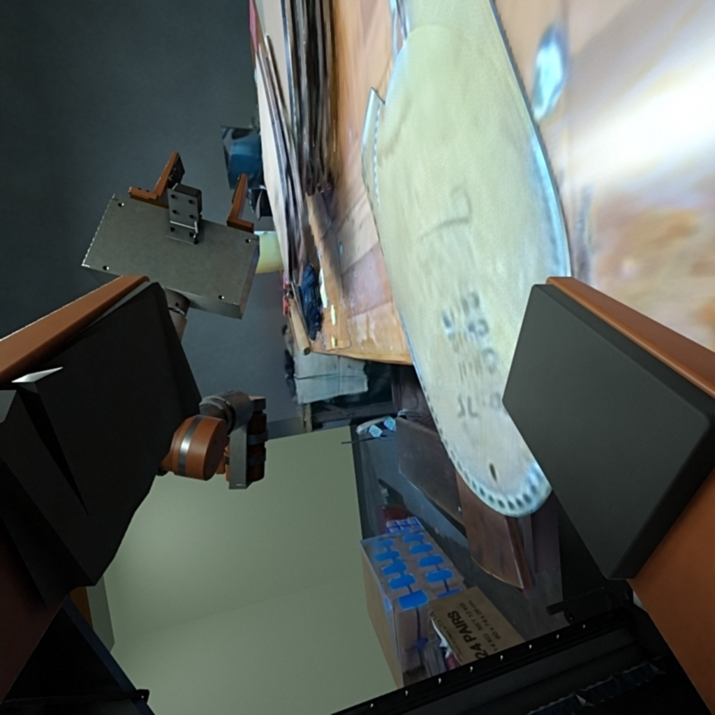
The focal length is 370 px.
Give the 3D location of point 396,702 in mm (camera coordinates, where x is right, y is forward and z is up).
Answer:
(41, 392, -369)

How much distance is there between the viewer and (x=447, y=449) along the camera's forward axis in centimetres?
22.3

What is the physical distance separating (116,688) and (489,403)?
407 mm

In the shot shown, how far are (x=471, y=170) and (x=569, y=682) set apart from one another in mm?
569

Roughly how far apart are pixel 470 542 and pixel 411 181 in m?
0.77

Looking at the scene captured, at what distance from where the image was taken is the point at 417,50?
0.647 ft

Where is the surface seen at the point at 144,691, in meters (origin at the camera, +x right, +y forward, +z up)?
(-0.192, 0.330, -0.301)

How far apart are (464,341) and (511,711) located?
468 mm

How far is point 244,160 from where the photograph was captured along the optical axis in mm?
827

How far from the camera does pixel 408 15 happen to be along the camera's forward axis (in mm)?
202

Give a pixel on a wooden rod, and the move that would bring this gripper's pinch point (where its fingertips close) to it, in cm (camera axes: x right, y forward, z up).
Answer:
(294,313), offset (-15.6, 84.2, 10.8)

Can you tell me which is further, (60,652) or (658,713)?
(658,713)

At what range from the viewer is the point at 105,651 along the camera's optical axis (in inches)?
12.72

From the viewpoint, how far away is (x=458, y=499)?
85.9 centimetres

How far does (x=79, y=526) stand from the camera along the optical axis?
4.1 cm

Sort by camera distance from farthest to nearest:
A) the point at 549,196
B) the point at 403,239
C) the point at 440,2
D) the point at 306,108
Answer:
the point at 306,108 > the point at 403,239 > the point at 440,2 > the point at 549,196

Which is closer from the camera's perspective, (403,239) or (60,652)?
(403,239)

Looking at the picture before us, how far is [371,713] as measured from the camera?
0.38 metres
